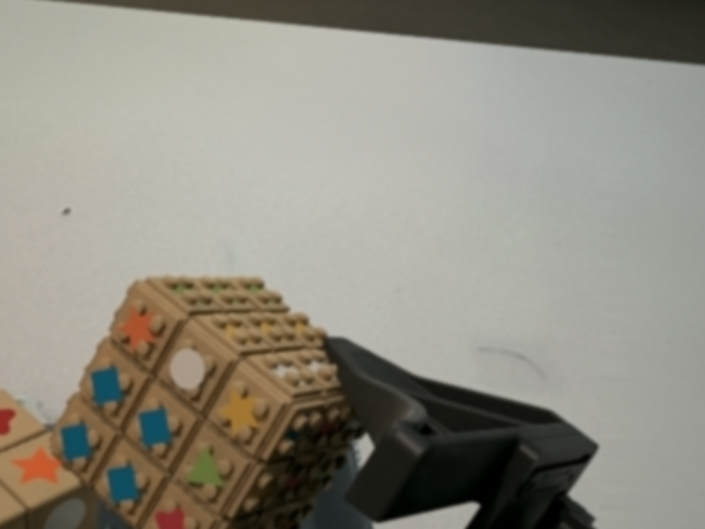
Range to the spot at pixel 19,360? 60.1 cm.
I need to know: is the spot at pixel 434,201 nearer the camera than the spot at pixel 259,362 is? Reply YES or NO. NO.
From where the camera is, is the spot at pixel 689,437 the more distant one compared to the spot at pixel 507,127? Reply YES or NO. NO.
What's the camera's distance to the spot at pixel 72,207? 73.7 cm.
How far from the camera would you say the spot at pixel 632,143 is? 94.8 cm.
Distance, the spot at pixel 632,143 to the spot at pixel 689,437? 37.1 cm.
